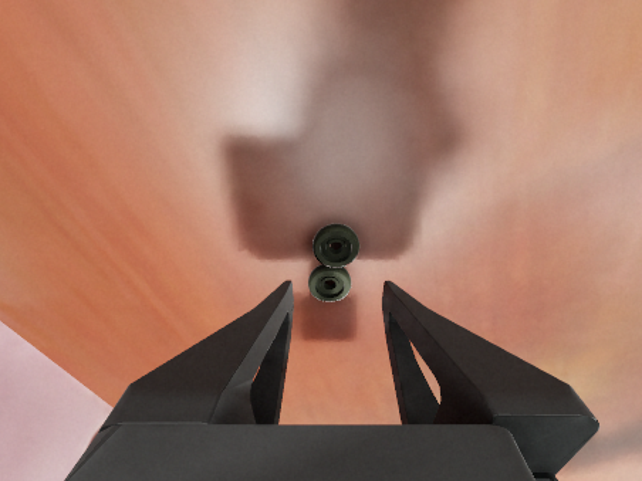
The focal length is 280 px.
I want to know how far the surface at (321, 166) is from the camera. 0.146 m
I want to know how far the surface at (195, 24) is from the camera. 0.119 m
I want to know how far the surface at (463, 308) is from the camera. 0.193 m
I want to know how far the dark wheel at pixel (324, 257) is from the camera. 0.166 m
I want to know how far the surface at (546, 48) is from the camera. 0.118 m
